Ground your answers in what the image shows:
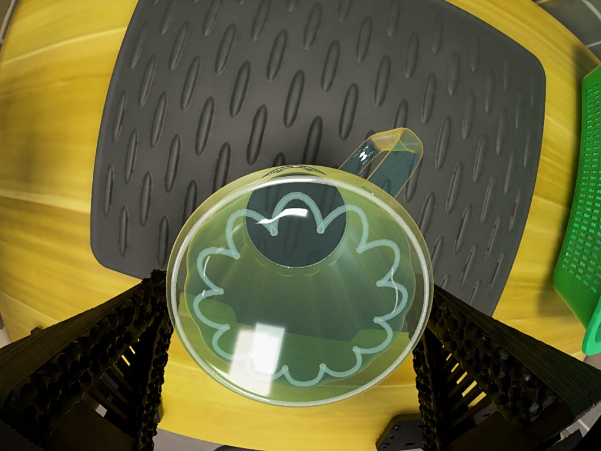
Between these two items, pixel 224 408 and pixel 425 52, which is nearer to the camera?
pixel 425 52

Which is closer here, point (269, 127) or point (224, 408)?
point (269, 127)

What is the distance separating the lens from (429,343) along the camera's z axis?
3.17 inches

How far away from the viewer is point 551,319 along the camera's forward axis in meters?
0.238

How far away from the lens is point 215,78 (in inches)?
6.93

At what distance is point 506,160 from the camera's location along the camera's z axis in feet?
0.633

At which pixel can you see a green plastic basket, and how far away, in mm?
(585, 299), 155 mm

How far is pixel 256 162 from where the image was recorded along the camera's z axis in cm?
19.1

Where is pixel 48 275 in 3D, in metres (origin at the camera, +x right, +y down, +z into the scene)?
(-0.278, 0.055, 0.208)

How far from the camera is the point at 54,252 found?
0.203 meters

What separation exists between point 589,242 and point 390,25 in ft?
0.923

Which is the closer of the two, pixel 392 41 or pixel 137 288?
pixel 137 288

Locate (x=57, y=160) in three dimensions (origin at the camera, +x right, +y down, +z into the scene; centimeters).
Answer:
(-23.3, -6.3, 18.5)

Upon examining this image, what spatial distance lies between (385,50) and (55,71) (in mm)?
313

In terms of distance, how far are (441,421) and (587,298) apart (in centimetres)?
24.9

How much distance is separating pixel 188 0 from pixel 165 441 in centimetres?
205.3

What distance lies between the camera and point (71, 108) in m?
0.176

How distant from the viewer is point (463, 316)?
64 mm
